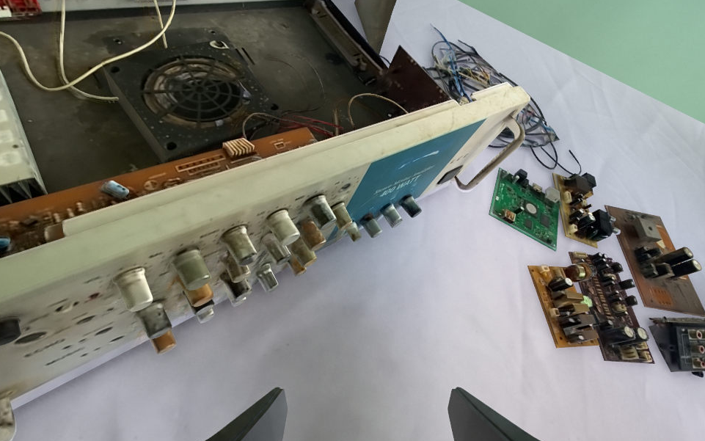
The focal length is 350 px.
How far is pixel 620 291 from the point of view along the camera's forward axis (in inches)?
17.55

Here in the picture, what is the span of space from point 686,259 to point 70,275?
0.646m

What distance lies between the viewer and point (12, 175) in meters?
0.260

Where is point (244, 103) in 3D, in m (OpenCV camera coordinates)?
(-0.108, -0.117, 0.356)

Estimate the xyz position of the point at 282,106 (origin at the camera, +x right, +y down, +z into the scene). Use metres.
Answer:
(-0.082, -0.133, 0.412)

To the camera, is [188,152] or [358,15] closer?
[188,152]

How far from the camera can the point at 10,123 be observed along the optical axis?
27.6 cm

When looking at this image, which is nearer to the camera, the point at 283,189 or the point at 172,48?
the point at 283,189

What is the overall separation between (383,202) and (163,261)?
0.199 m

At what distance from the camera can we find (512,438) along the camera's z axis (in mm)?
70

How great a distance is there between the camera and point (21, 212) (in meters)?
0.187

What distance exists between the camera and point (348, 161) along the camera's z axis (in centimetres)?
22.0

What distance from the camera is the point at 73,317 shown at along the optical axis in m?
0.174

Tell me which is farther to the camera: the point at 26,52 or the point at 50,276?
the point at 26,52

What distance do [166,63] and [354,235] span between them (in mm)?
253

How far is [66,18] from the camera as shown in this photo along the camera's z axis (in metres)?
0.373

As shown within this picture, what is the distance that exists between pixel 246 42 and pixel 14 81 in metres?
0.231

